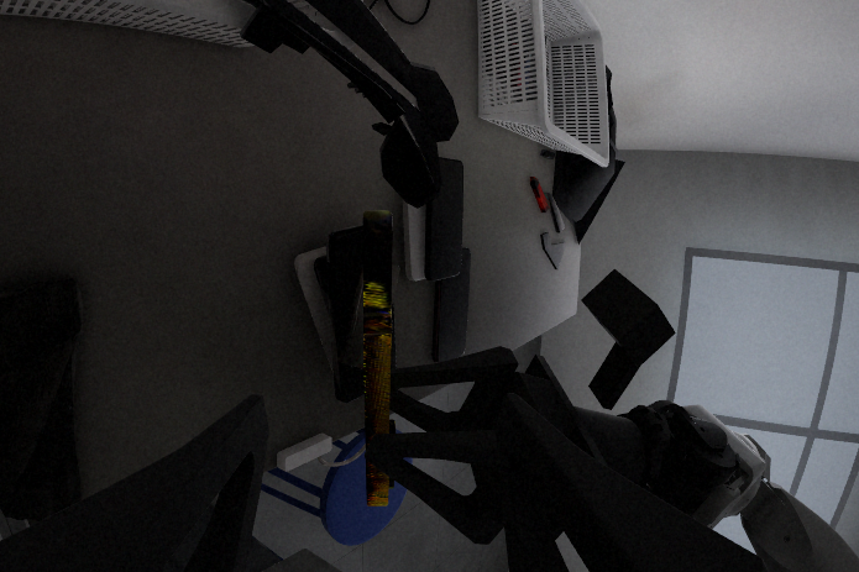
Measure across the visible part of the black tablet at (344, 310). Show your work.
True size ≈ 16.5 cm
Endpoints: (344, 228), (346, 403)
Apparent size = √((346 - 344)² + (403 - 228)²) = 175 px
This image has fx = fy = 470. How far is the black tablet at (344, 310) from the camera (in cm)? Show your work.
Depth = focal length × true size / apparent size = 470 × 16.5 / 175 = 44.3 cm
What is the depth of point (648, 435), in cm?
23.0
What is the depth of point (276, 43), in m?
0.247
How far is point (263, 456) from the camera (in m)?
0.111
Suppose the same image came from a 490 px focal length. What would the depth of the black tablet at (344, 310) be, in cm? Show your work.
Depth = focal length × true size / apparent size = 490 × 16.5 / 175 = 46.2 cm
